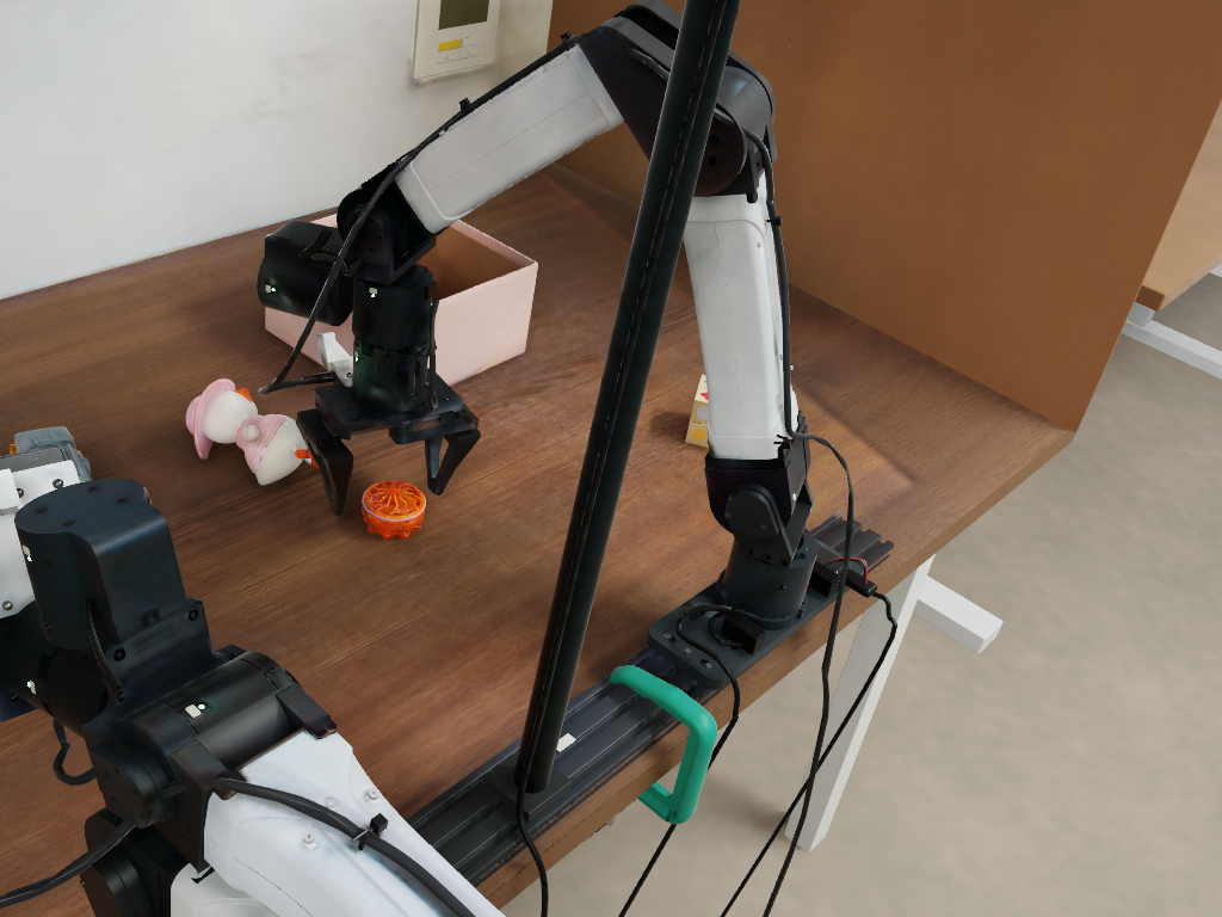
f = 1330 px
Operator: How wide is the orange round slotted toy at column 388, row 498 where the fingers would close on it?
Robot: 0.051 metres
Operator: Length of the straight line joining the orange round slotted toy at column 388, row 498 and the mast cable at column 622, row 371?
Robot: 0.465 metres
